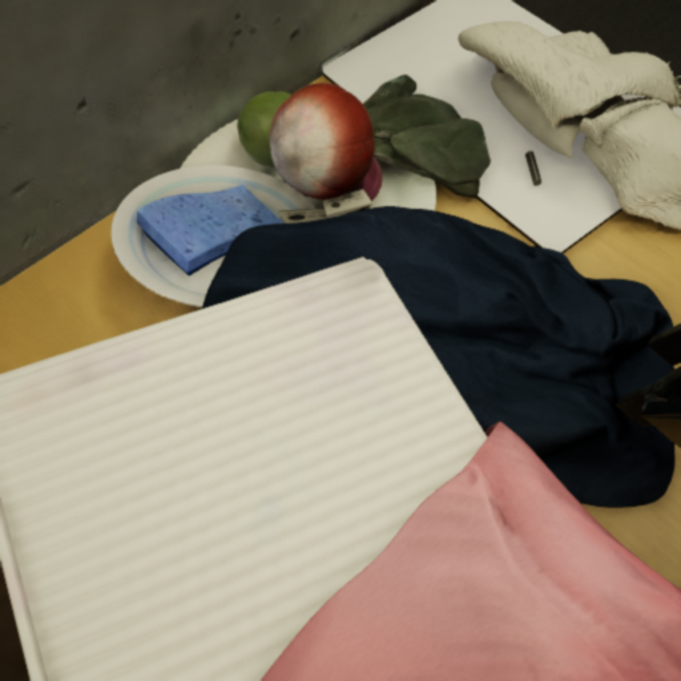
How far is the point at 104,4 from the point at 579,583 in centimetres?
52.8

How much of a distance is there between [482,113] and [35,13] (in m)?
0.378

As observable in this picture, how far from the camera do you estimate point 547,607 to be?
9.92 inches

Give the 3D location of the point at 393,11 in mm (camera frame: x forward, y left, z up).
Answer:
(840, -50, 315)

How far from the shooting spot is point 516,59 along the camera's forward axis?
69.7cm

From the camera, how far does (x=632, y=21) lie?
195.9 centimetres

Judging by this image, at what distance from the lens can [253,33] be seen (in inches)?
28.84

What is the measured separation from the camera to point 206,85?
732 mm

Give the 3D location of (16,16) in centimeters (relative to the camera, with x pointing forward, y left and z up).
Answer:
(57.7, 21.3, 21.3)

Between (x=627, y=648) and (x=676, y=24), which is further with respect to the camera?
(x=676, y=24)

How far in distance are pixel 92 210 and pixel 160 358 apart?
1.464 feet

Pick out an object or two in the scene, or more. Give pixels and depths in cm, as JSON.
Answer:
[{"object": "red white ball", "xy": [323, 145], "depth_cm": 64.0}, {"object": "white towel", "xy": [592, 85], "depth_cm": 67.8}]

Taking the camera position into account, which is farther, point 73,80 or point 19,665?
point 73,80

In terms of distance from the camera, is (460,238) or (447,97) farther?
(447,97)

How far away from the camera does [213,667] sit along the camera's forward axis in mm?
259

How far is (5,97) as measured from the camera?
1.996 feet

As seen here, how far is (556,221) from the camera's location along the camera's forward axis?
0.700 m

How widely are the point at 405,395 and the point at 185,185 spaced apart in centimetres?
46.1
